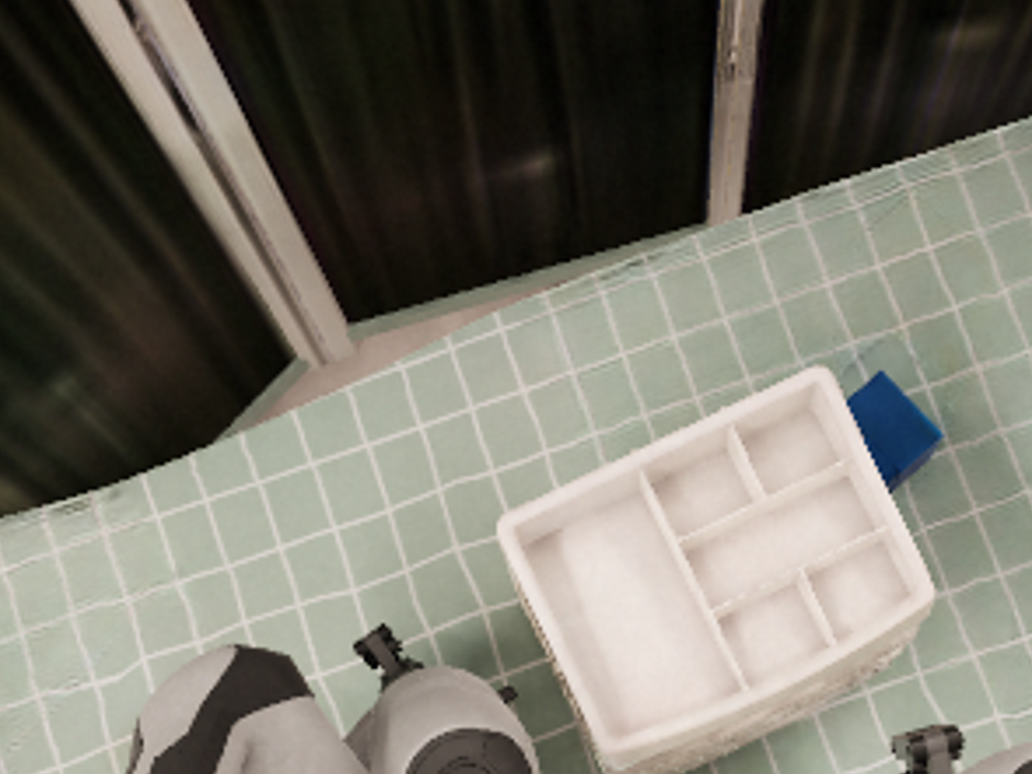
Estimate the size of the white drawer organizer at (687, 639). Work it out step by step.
Physical size: about 22.0 cm
Edges: (551, 665), (891, 498)
Apparent size = sqrt((891 - 551)^2 + (665 - 498)^2) = 379 px
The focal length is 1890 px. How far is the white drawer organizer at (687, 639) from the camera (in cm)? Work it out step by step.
Distance = focal length * physical size / apparent size = 1890 * 22.0 / 379 = 109.7 cm
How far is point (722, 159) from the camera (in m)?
1.910
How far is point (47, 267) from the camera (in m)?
1.530
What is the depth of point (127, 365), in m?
1.771
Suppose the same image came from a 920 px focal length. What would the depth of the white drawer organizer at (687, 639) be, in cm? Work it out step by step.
Distance = focal length * physical size / apparent size = 920 * 22.0 / 379 = 53.4 cm
